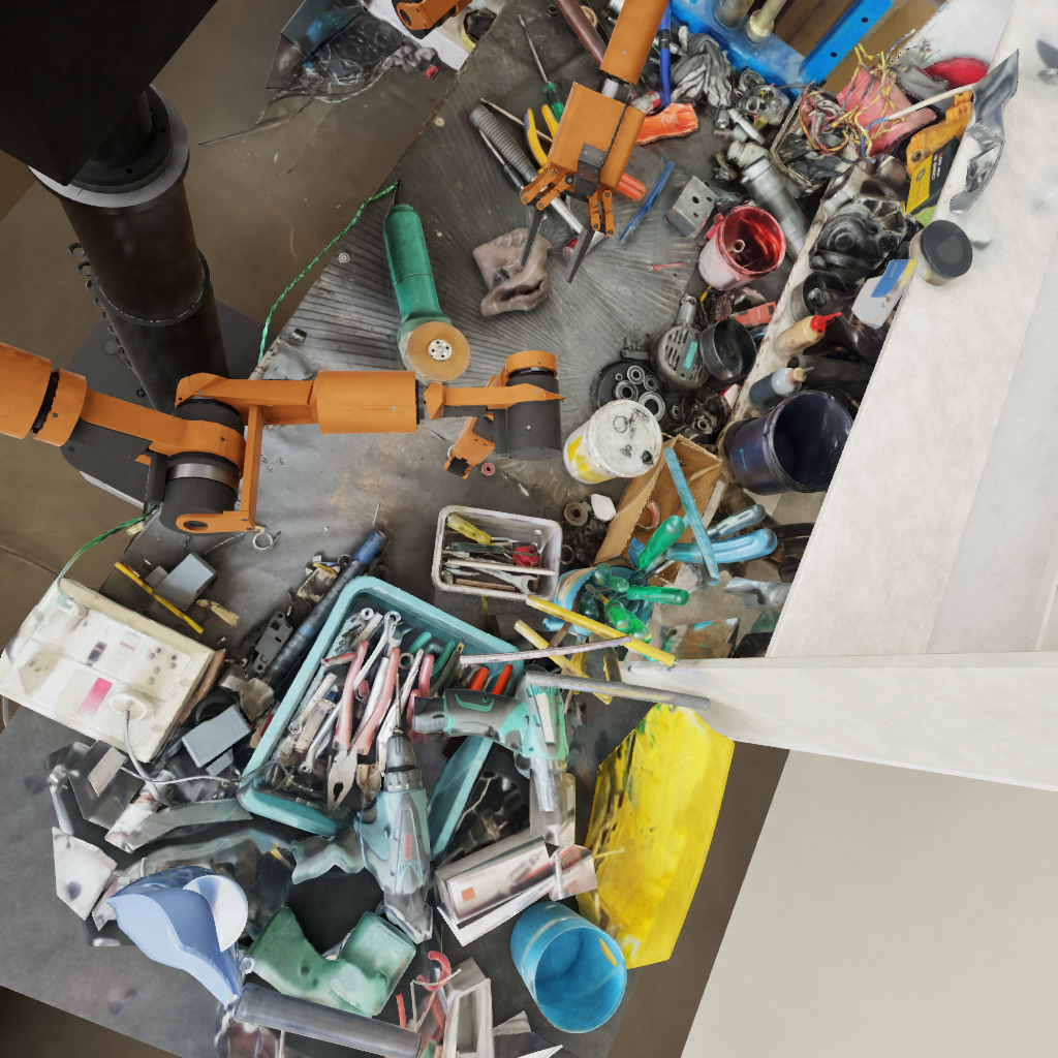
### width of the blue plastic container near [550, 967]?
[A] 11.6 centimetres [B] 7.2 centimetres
A

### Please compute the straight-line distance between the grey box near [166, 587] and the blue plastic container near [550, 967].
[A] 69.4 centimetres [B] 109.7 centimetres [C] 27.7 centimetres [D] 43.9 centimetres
A

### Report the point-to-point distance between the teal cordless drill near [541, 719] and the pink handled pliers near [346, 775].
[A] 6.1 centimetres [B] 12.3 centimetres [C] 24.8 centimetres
C

